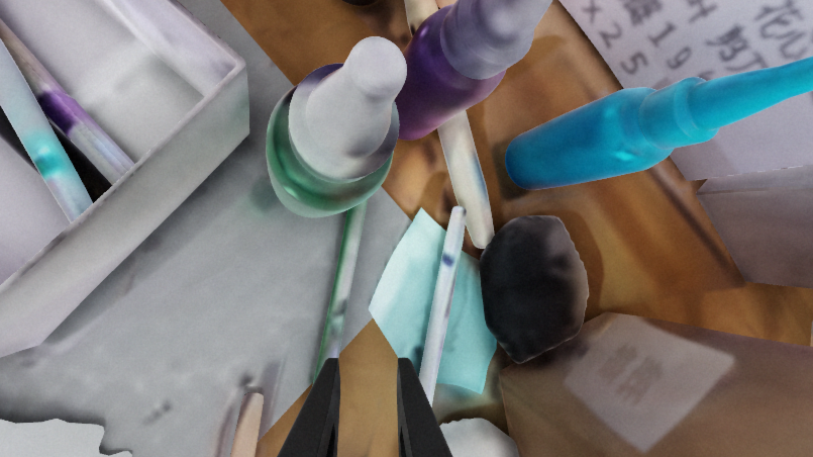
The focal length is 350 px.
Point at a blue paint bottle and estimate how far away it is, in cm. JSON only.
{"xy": [530, 159], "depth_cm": 16.2}
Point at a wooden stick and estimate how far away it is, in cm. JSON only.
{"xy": [249, 424], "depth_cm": 14.2}
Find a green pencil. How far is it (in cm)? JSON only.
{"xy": [338, 315], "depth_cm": 14.7}
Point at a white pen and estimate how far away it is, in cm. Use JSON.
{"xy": [434, 328], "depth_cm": 15.8}
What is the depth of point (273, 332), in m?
0.148
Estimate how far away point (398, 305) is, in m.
0.162
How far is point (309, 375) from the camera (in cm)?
15.1
